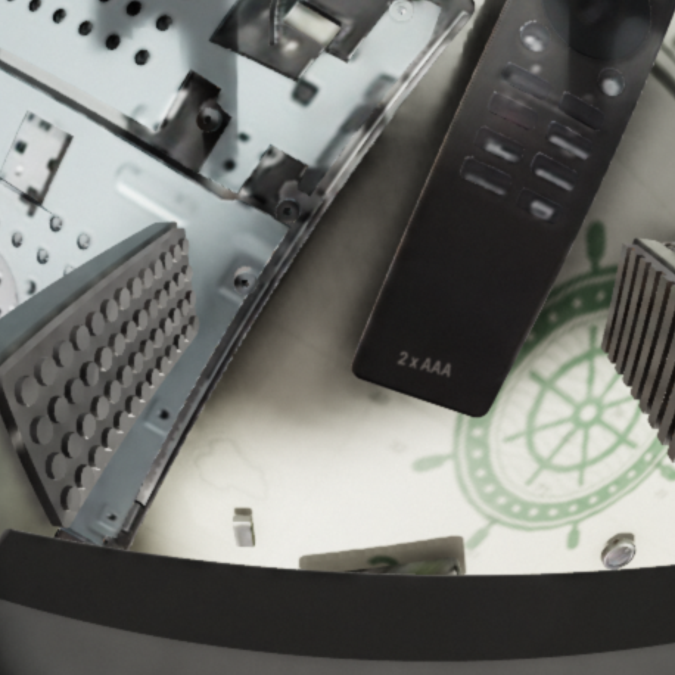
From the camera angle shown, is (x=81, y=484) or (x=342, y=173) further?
(x=342, y=173)

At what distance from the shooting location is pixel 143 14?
112 millimetres

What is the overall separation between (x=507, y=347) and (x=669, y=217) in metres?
0.071

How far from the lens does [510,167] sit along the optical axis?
0.120m

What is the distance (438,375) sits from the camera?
141 mm

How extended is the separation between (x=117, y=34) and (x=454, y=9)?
0.280 feet

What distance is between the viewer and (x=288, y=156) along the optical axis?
4.96 inches

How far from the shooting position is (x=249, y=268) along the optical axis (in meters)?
0.133

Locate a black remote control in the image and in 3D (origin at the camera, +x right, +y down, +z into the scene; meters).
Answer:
[550,36], at (0.050, -0.076, 0.108)

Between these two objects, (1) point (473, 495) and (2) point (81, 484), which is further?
(1) point (473, 495)

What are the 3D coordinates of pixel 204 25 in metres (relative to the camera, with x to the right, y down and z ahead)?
(-0.035, -0.078, 0.113)

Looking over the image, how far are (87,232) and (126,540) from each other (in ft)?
0.359

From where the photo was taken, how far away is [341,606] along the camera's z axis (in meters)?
0.023

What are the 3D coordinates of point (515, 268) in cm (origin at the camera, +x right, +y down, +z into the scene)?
(4.6, -1.8, 13.0)

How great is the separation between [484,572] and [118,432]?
0.171 meters

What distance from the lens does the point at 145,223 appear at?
129 millimetres

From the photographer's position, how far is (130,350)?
0.245 ft

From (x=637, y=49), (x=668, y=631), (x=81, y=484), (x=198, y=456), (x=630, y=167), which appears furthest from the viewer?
(x=198, y=456)
